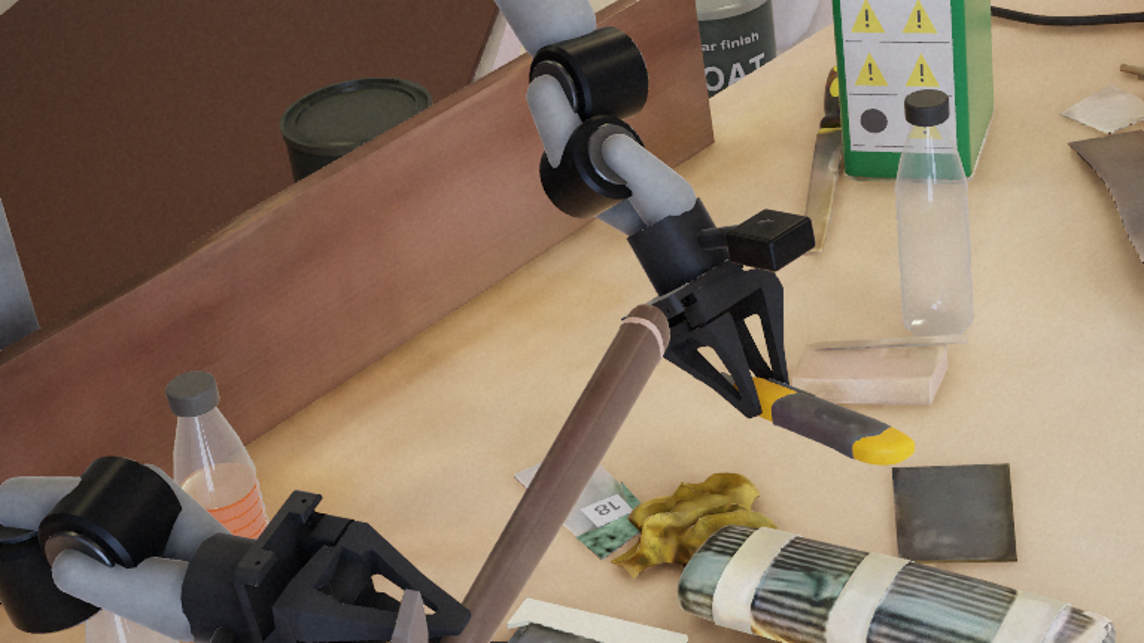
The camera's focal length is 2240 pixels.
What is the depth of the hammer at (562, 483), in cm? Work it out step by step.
True span ≈ 2.7 cm
Opposite edges: (537, 468), (581, 494)
Apparent span = √((581 − 537)² + (494 − 468)²) = 51 px
Distance = focal length × true span ÷ apparent span = 2240 × 2.7 ÷ 51 = 118.6 cm
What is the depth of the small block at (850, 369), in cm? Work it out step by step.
True span ≈ 11.4 cm
Opposite edges: (795, 369), (947, 369)
Apparent span = 947 − 795 = 152 px
Distance = focal length × true span ÷ apparent span = 2240 × 11.4 ÷ 152 = 168.0 cm
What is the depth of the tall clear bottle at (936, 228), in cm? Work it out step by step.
True span ≈ 5.3 cm
Opposite edges: (898, 231), (969, 227)
Apparent span = √((969 − 898)² + (231 − 227)²) = 71 px
Distance = focal length × true span ÷ apparent span = 2240 × 5.3 ÷ 71 = 167.2 cm
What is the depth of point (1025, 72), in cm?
210.5
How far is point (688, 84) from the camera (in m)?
2.015
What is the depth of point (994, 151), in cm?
198.4
